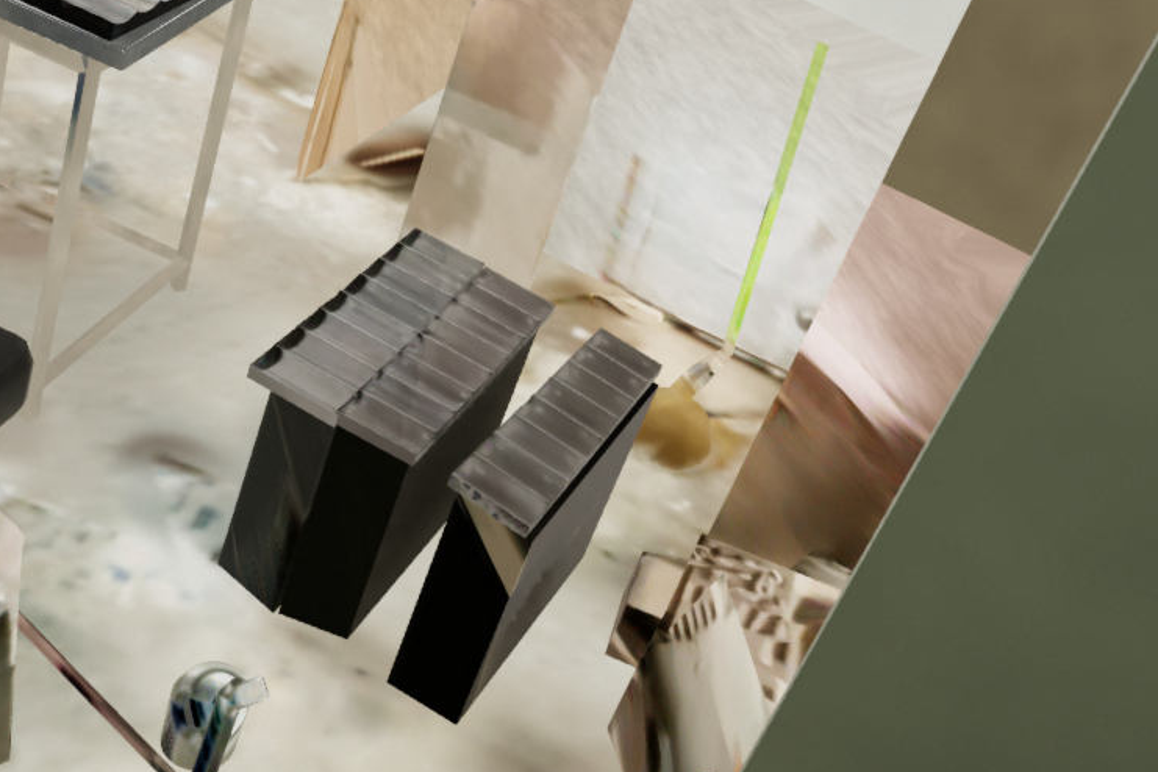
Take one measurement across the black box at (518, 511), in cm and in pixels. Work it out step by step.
Physical size ≈ 64.1 cm
Edges: (407, 695), (623, 341)
Size in the image = √((623 − 407)² + (695 − 341)²) = 415 px
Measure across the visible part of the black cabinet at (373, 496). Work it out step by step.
Physical size ≈ 62.7 cm
Edges: (303, 622), (499, 274)
Size in the image = √((499 − 303)² + (622 − 274)²) = 399 px
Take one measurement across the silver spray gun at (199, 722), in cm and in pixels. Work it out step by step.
Physical size ≈ 10.9 cm
Edges: (168, 704), (235, 744)
Size in the image = √((235 − 168)² + (744 − 704)²) = 78 px
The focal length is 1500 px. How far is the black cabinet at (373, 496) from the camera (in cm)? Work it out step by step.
Depth = focal length × physical size ÷ size in the image = 1500 × 62.7 ÷ 399 = 235.7 cm
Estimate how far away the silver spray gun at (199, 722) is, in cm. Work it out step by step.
Depth = focal length × physical size ÷ size in the image = 1500 × 10.9 ÷ 78 = 209.6 cm
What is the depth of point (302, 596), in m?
2.260
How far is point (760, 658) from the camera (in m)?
2.090
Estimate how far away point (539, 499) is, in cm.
209.2
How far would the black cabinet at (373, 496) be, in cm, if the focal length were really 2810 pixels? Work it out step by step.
Depth = focal length × physical size ÷ size in the image = 2810 × 62.7 ÷ 399 = 441.6 cm
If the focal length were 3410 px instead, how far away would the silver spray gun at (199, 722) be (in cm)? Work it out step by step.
Depth = focal length × physical size ÷ size in the image = 3410 × 10.9 ÷ 78 = 476.5 cm
